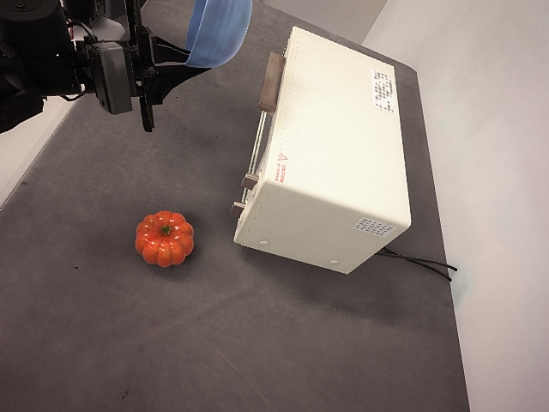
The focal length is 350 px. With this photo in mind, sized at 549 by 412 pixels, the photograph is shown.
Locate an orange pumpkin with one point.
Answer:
(162, 241)

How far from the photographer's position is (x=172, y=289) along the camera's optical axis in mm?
514

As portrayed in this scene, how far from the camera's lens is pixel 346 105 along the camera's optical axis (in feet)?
1.77

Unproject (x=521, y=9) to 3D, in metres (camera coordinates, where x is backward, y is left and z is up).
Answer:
(-0.733, -0.519, 0.414)

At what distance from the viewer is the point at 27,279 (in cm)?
46.0

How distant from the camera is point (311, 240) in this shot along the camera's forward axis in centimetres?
51.4

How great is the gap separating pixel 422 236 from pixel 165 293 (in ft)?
1.73

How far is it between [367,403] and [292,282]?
209 millimetres

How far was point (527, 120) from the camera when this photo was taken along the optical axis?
0.63 meters

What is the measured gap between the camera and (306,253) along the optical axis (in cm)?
54.9

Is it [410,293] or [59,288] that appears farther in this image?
[410,293]

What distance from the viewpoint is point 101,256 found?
1.660 feet

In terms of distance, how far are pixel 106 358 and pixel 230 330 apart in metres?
0.16

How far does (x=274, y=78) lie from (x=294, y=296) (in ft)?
1.15

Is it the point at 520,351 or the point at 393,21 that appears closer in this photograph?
the point at 520,351

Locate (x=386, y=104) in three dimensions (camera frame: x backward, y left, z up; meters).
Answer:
(-0.577, -0.185, 0.168)

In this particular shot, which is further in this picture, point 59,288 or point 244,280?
point 244,280

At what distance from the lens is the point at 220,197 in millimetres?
623

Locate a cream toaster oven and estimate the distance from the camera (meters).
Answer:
[322,180], 0.441 meters
